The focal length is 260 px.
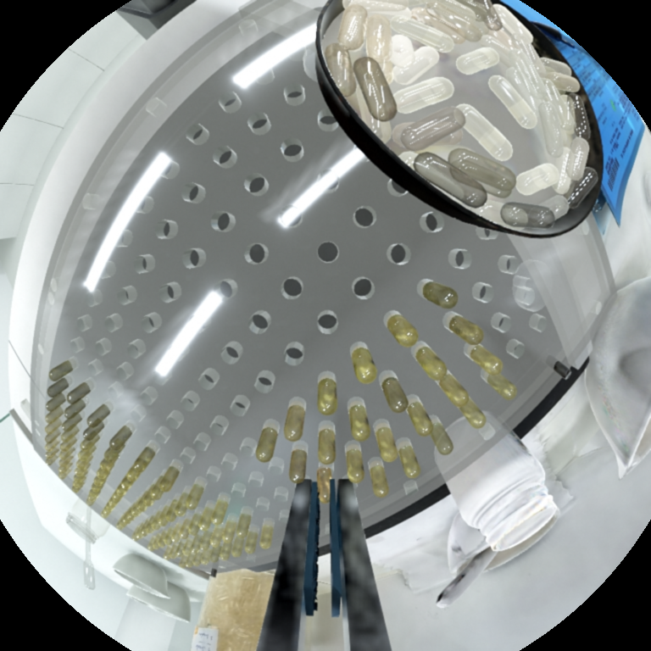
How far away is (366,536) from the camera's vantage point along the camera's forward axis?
6.88 inches

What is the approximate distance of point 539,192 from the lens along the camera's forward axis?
0.204ft

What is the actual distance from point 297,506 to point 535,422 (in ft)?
0.589

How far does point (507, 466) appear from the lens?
3.46 inches

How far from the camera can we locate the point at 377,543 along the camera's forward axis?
0.207 m

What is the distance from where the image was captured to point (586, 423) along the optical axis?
173 millimetres

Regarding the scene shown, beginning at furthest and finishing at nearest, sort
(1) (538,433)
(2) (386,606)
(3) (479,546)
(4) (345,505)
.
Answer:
(2) (386,606)
(1) (538,433)
(3) (479,546)
(4) (345,505)

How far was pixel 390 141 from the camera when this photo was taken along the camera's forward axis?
0.197ft

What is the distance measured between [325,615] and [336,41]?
1.948 feet

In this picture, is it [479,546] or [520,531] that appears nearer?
[520,531]

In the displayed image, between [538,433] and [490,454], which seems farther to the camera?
[538,433]

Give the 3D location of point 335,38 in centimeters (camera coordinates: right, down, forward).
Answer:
(0.3, -9.4, 4.8)

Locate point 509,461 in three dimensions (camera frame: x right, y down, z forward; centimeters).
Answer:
(8.6, 6.4, 9.0)

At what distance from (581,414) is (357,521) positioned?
28.0cm

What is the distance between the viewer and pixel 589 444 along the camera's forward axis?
18.0 centimetres

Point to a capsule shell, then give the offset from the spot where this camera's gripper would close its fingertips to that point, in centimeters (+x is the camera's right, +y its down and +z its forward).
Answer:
(421,131), offset (2.3, -11.8, -4.3)

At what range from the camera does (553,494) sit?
0.587ft

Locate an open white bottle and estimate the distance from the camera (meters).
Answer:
(509, 492), 0.080 meters
